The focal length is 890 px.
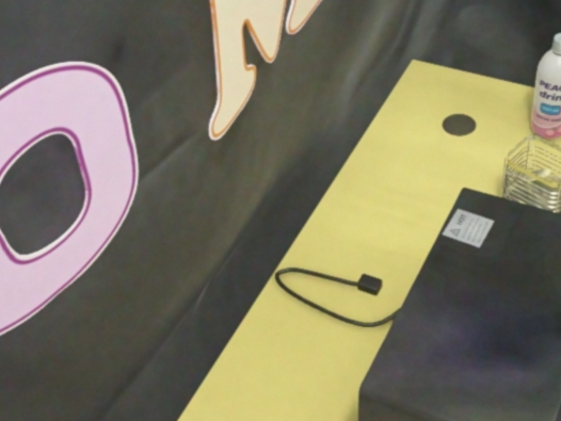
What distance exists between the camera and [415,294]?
1.085m

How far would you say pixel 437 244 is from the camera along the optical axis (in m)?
1.137

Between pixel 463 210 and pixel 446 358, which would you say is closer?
pixel 446 358

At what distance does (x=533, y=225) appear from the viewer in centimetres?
114.3

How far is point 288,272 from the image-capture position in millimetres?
1399

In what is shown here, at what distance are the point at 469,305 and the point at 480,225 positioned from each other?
132mm

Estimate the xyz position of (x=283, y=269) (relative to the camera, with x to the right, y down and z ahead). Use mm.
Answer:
(4, 92, 1398)

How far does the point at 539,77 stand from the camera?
1475 millimetres

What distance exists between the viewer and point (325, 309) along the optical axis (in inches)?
52.51

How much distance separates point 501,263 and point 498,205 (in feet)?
0.333

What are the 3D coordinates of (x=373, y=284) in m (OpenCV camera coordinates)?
(0.141, 0.111, 1.346)

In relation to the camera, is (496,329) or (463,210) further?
(463,210)

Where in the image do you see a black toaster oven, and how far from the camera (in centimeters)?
(532,307), 105.5 centimeters

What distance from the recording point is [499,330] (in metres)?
1.036

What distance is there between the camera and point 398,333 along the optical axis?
1.049 metres

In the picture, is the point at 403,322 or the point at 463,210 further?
the point at 463,210

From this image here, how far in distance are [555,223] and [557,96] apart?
405 mm

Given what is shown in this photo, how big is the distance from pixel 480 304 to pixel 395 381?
0.149 m

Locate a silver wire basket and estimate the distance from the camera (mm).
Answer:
(517,193), 1461 mm
